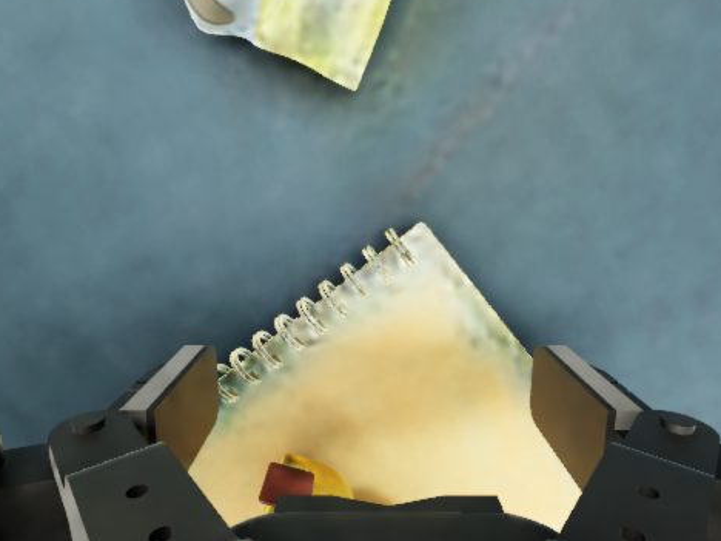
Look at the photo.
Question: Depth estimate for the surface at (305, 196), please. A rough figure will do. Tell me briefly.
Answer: 6 inches or so.

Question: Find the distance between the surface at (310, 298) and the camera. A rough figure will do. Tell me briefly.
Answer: Estimated at 6 inches.

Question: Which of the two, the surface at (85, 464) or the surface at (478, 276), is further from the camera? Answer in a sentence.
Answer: The surface at (478, 276), it's more distant.

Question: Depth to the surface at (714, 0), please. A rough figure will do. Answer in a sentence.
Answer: I'd estimate 5 inches.

